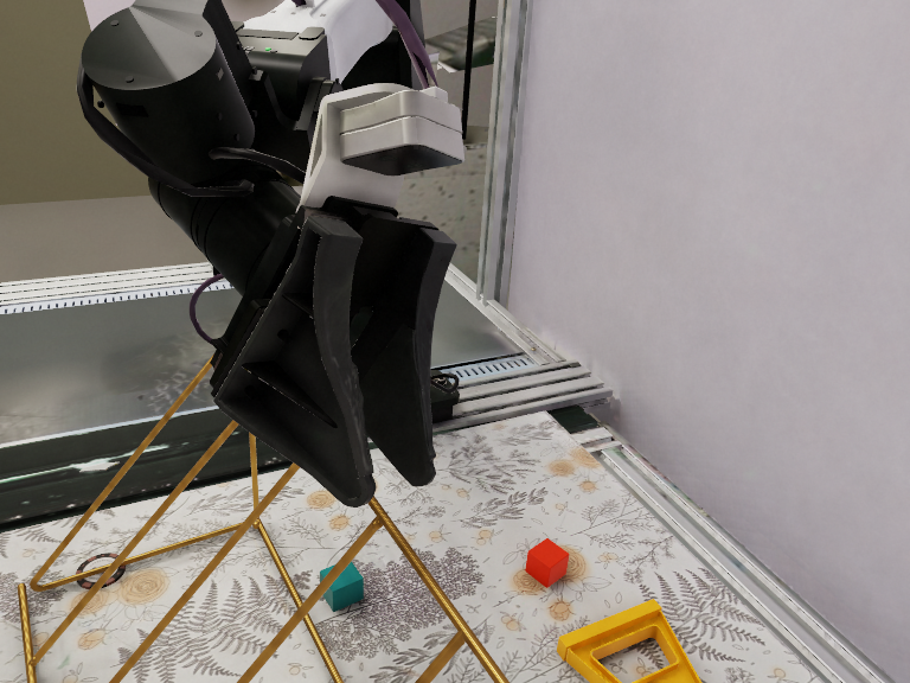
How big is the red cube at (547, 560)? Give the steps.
True size ≈ 3.5 cm
Edge pixels: (535, 578), (558, 546)
Apparent size = sqrt((558 - 535)^2 + (578 - 546)^2) = 39 px
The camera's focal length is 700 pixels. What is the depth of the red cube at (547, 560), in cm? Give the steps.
Depth = focal length * true size / apparent size = 700 * 3.5 / 39 = 62.8 cm
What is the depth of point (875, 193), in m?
0.57
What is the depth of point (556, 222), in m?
1.00
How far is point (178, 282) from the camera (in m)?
1.15
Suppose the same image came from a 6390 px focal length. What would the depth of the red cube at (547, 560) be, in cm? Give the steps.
Depth = focal length * true size / apparent size = 6390 * 3.5 / 39 = 573.5 cm
